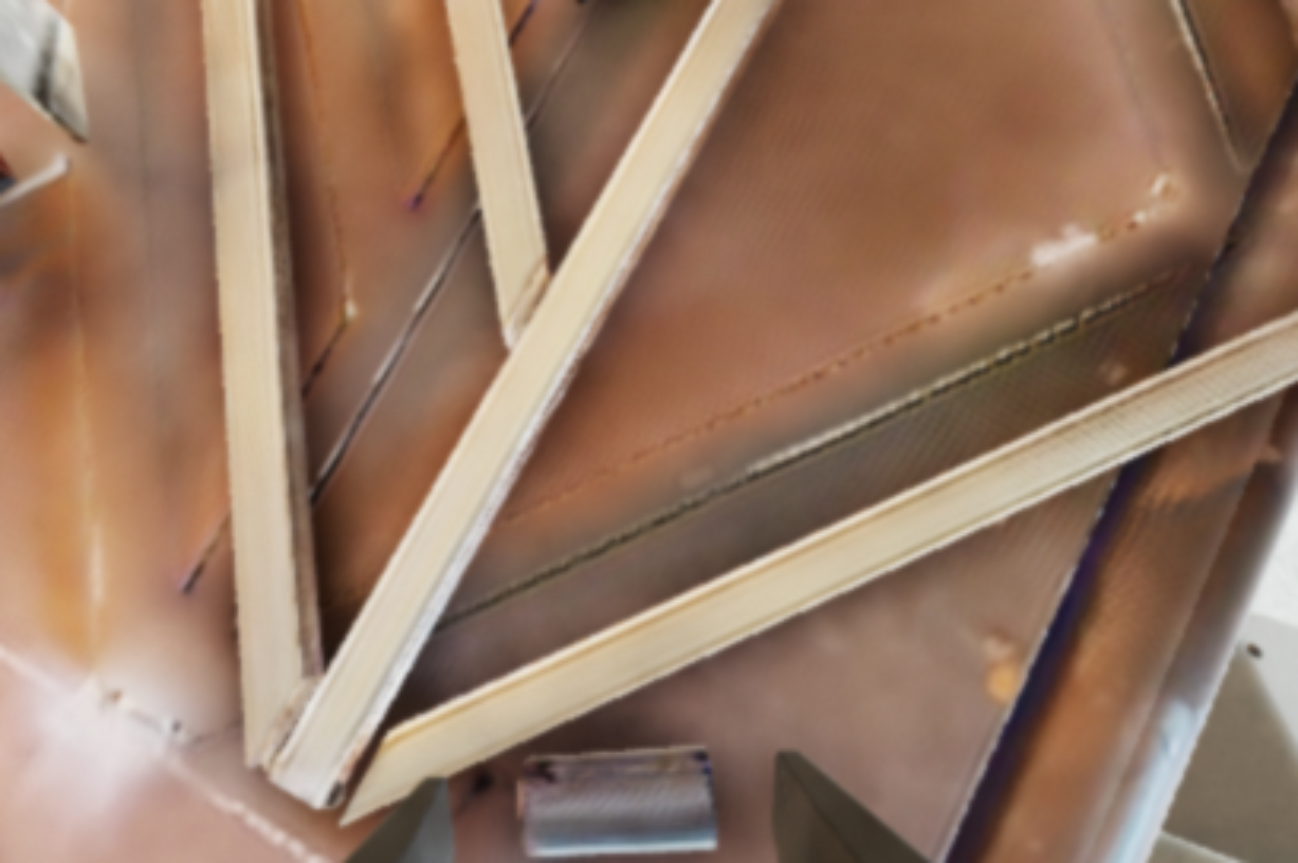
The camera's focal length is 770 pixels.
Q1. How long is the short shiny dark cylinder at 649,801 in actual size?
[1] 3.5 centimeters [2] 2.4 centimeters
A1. 1

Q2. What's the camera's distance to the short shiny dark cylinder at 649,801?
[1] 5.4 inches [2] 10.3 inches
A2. 1

